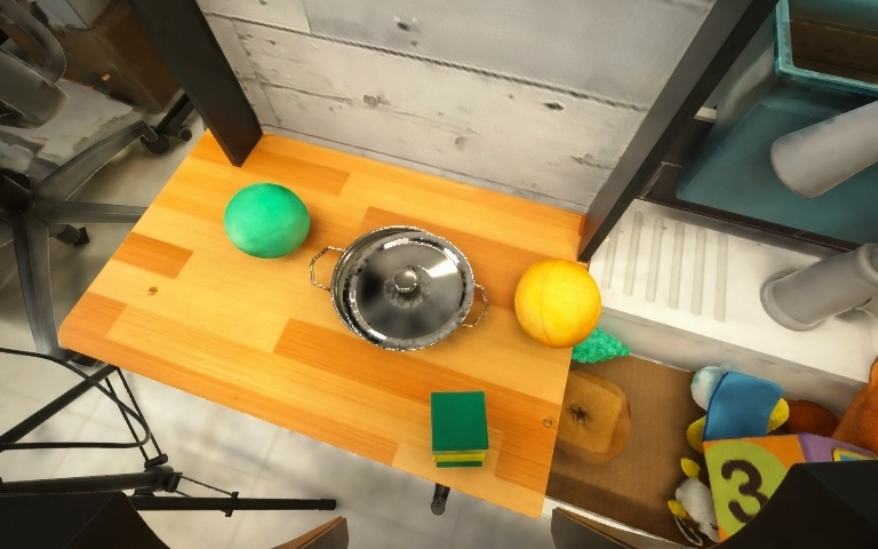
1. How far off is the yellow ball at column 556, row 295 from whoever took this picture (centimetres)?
26.6
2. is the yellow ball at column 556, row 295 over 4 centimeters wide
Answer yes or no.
Yes
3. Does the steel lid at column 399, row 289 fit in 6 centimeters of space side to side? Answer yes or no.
No
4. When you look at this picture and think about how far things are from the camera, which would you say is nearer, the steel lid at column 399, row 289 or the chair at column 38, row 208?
steel lid
